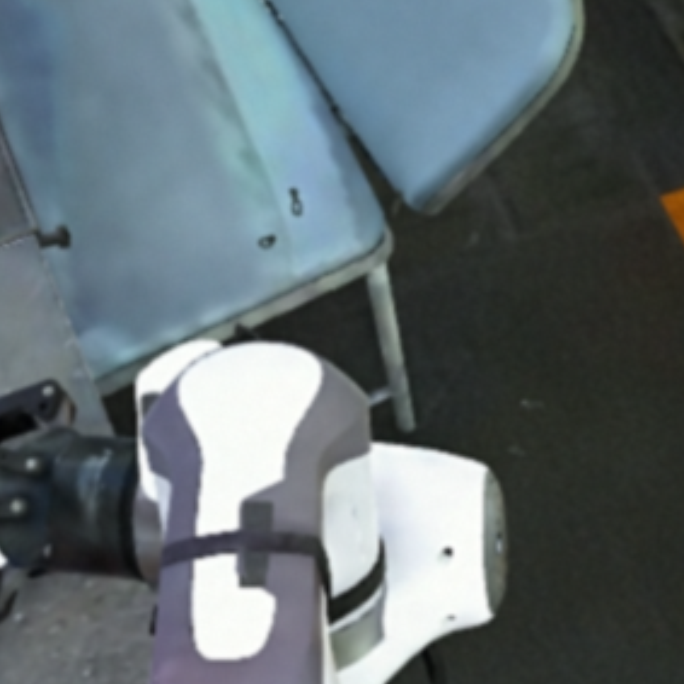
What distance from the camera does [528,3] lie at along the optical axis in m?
1.433

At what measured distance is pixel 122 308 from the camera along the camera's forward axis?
62.11 inches

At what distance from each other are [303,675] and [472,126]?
2.947 ft

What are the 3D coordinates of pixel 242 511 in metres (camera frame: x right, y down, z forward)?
(-0.038, 0.065, 0.706)

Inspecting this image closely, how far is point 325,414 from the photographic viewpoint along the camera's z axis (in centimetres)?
76.6

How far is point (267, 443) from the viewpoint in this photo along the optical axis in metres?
0.744

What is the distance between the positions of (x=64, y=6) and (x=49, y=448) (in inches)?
32.29

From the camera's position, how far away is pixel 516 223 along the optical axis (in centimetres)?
235.1

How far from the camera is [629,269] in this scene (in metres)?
2.344

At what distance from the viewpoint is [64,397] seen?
100.4 cm

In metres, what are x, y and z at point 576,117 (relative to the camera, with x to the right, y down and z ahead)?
(0.307, -0.296, 2.416)

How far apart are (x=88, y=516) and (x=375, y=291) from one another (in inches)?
34.98

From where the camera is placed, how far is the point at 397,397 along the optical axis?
2.101m

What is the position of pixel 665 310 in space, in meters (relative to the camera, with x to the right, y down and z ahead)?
(0.405, -0.040, 2.329)

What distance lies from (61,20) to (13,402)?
779mm

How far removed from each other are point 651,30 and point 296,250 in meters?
1.030

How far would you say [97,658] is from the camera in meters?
1.124
